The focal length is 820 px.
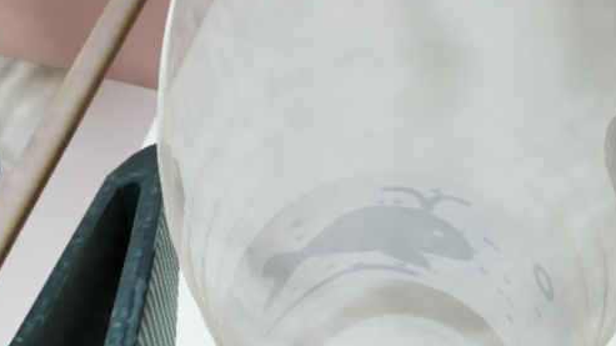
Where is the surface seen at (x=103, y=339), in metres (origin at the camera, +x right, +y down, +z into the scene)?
(-0.026, 0.021, 0.104)

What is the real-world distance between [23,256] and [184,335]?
19.82 inches

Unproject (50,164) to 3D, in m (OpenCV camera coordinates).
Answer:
(-0.104, -0.004, 0.330)

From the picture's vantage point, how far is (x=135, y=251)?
96 mm

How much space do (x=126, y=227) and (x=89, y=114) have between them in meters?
0.709

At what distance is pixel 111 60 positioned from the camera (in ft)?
1.180

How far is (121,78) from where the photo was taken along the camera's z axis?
0.810 m

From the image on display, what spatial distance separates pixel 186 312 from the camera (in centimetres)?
26.2

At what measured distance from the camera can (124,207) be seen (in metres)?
0.110

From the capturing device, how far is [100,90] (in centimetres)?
80.8

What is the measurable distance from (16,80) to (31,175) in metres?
0.537

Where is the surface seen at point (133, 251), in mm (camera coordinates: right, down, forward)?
(-20, 9, 96)

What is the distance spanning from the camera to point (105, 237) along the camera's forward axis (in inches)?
4.10

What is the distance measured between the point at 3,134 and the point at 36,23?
0.365 ft

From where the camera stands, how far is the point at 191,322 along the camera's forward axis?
26.1 centimetres

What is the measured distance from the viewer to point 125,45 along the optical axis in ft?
2.492
